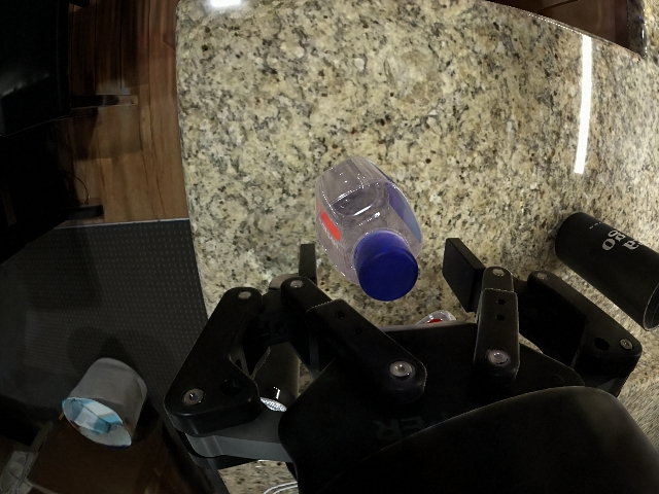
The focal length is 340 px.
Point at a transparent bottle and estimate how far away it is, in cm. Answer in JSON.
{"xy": [360, 209], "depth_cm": 19.0}
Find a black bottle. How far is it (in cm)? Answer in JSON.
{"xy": [620, 270], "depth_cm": 24.7}
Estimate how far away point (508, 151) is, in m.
0.32
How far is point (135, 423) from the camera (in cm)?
142.5
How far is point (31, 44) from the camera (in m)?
0.54
